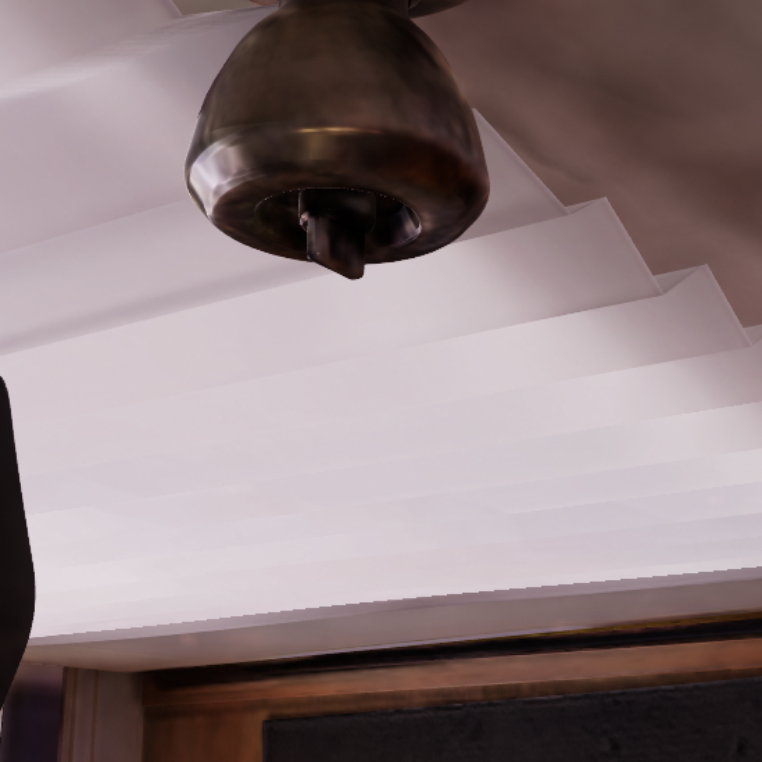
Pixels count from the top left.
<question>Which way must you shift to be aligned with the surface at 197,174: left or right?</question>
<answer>left</answer>
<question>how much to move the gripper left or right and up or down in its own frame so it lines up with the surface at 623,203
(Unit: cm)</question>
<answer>right: 2.8, down: 8.2</answer>
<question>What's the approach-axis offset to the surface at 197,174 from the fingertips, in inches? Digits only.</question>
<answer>4.3</answer>
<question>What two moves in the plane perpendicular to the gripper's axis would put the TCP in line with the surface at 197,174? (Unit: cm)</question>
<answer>left: 5.0, down: 2.2</answer>
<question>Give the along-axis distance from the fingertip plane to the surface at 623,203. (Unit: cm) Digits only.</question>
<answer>25.0</answer>
